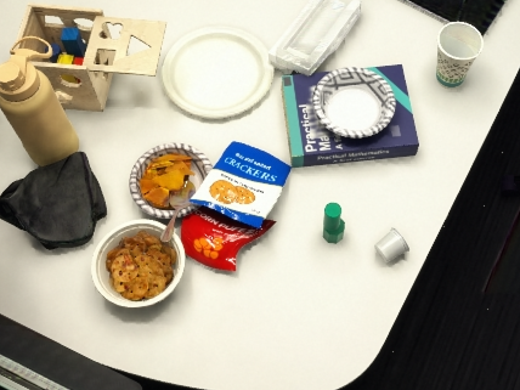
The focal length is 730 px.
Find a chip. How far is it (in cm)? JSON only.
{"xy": [175, 184], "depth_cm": 131.2}
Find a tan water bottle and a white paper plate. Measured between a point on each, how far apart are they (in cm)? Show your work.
Tan water bottle: at (41, 114), depth ≈ 121.9 cm
White paper plate: at (237, 73), depth ≈ 147.0 cm
Difference in the image plane ≈ 31.6 cm
Depth difference = 147.0 - 121.9 = 25.1 cm
Distance = √(difference in the image plane² + depth difference²) = √(31.6² + 25.1²) = 40.4 cm
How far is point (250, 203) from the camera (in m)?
1.27
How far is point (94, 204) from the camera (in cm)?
130.4
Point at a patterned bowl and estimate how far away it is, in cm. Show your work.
Pixel: (339, 106)
Edge pixels: (312, 102), (394, 102)
Size in pixels = 394 - 312 = 82 px
Real size ≈ 15.2 cm
Depth = focal length · real size / size in pixels = 730 · 15.2 / 82 = 135.3 cm
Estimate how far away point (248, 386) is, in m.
1.19
